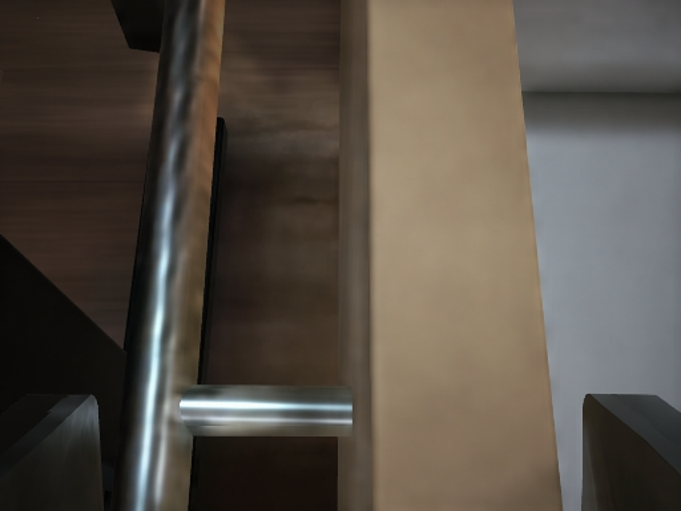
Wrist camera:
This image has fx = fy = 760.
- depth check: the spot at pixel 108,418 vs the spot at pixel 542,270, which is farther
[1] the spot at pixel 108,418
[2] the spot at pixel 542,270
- 1
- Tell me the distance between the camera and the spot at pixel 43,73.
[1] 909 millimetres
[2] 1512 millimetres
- 1
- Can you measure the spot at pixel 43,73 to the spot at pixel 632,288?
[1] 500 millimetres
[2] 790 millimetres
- 2
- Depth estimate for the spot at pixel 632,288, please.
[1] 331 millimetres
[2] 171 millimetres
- 1
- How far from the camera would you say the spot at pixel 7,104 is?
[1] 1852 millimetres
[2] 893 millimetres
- 2
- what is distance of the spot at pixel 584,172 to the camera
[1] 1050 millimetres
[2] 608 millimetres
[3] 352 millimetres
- 3
